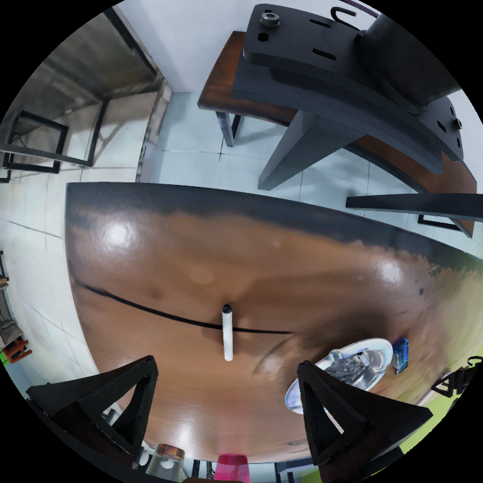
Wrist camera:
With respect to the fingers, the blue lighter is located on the right.
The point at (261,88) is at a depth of 9.0 cm.
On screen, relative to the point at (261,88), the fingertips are lower.
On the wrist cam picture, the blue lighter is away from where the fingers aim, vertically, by 8.7 cm down.
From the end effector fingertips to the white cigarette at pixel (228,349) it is 3.1 cm.
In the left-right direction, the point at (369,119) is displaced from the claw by 10.3 cm right.
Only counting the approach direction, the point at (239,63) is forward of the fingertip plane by 2.5 cm.
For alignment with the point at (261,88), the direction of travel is right.
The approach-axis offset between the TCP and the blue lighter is 2.8 cm.
